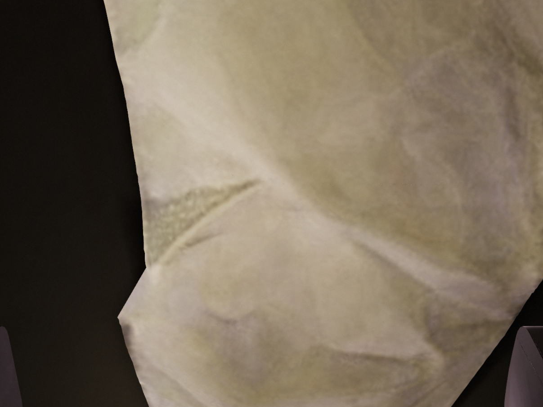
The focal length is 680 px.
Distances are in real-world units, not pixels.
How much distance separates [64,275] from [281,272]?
2.44 inches

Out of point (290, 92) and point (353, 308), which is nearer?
point (290, 92)

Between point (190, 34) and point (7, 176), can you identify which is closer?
point (190, 34)

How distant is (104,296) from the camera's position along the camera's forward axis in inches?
7.56

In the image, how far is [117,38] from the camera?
0.500 feet

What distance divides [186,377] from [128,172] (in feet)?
0.189

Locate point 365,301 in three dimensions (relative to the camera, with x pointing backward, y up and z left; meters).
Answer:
(-0.177, -0.026, -0.025)

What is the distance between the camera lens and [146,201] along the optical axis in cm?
17.0

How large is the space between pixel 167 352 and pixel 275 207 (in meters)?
0.050

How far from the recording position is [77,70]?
6.42 inches

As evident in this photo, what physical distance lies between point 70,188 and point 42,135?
16mm

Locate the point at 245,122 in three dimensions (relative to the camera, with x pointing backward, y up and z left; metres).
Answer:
(-0.152, 0.018, 0.006)

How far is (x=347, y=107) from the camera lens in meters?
0.150

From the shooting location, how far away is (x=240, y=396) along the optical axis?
0.614ft

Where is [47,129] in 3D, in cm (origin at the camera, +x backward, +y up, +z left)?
(-17.0, 1.8, 5.6)

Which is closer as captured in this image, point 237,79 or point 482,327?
point 237,79

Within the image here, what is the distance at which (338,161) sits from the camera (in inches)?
6.13

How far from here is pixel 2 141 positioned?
0.562ft

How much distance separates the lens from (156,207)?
0.170 m

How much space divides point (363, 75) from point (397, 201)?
0.105 feet

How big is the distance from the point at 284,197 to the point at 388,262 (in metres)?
0.032
